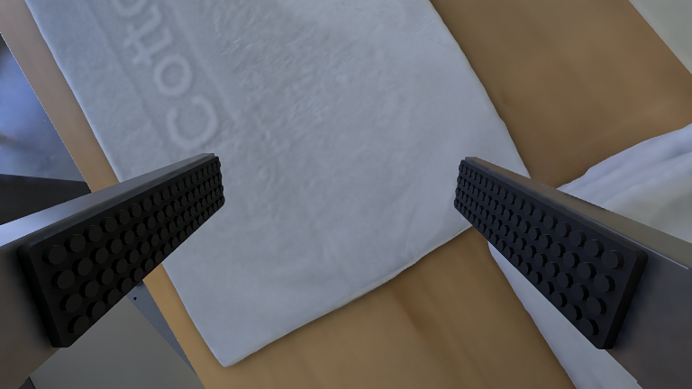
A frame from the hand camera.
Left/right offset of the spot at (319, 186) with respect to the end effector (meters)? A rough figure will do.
I'd say 0.02m to the left.
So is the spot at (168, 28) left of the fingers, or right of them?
Left, judging by the image.
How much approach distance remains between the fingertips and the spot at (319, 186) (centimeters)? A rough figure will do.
Estimated 14cm.
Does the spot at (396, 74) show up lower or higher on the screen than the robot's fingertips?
In the picture, the spot at (396, 74) appears higher than the robot's fingertips.
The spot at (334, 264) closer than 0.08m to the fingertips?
No
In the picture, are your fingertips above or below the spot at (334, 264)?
The fingertips appear above the spot at (334, 264) in the picture.
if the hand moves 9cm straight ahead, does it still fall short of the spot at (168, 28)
Yes
